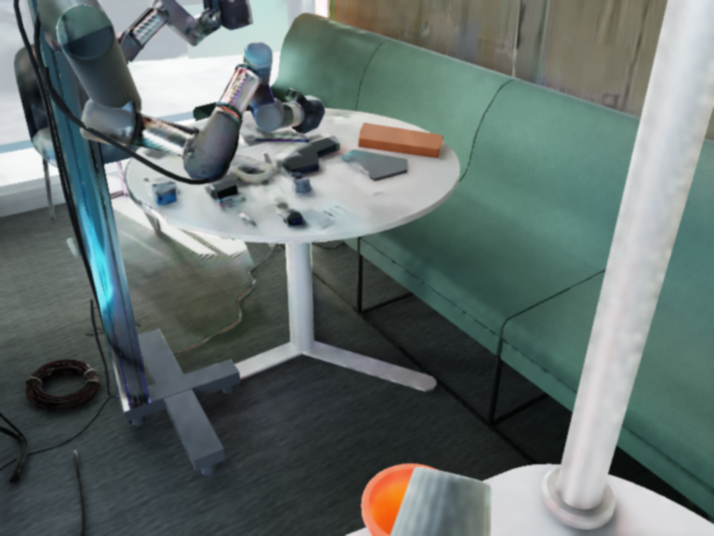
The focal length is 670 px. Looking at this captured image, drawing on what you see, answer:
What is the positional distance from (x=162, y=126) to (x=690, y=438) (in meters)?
1.342

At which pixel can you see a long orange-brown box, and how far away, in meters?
[389, 141], 2.084 meters

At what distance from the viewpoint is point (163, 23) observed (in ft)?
5.594

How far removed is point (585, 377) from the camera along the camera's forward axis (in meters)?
0.343

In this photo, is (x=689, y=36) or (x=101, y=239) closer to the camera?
(x=689, y=36)

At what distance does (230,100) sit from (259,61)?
107 mm

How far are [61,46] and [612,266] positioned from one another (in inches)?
43.94

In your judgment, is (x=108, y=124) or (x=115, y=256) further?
(x=115, y=256)

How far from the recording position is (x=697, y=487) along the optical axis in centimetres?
149.3

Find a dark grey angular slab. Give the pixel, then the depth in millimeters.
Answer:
(370, 161), 1997 millimeters

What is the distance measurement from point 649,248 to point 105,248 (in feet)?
5.441

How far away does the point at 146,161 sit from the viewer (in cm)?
130.3

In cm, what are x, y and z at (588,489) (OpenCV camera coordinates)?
(12.9, 12.3, 37.2)

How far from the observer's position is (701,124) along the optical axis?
261 mm

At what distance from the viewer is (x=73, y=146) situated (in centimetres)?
159.9

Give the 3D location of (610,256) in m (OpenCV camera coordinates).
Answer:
(0.117, -0.005, 0.308)

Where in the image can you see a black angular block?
(301, 165)

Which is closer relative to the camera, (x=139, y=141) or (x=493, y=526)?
(x=493, y=526)

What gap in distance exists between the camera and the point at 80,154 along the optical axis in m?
1.609

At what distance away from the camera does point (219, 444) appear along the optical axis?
1907 millimetres
